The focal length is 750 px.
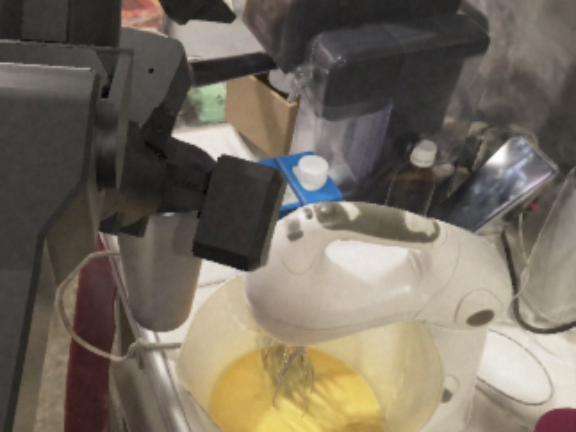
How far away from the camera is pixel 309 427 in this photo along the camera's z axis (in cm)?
72.4

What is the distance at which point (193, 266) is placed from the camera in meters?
0.537

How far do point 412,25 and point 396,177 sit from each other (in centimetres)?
18.8

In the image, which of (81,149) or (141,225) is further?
(141,225)

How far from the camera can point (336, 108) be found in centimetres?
85.3

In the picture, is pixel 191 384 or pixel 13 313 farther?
pixel 191 384

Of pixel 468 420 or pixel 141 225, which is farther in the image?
pixel 468 420

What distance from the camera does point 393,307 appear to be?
643 mm

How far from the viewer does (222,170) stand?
0.420 meters

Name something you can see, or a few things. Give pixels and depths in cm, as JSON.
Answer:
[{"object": "black smartphone", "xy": [477, 209], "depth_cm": 92.2}, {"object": "white stand mixer", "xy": [446, 286], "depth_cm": 64.5}]

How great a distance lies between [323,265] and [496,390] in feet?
1.106

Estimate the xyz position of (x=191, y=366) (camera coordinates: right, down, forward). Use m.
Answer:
(-0.087, 0.136, 0.677)

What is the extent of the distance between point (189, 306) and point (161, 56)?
0.232 m

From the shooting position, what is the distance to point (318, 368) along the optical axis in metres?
0.777

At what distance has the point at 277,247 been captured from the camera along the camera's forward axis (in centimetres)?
59.6

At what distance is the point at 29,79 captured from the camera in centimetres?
25.9

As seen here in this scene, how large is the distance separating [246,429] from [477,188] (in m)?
0.416

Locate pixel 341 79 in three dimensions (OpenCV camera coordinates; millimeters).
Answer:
(59, -152, 829)
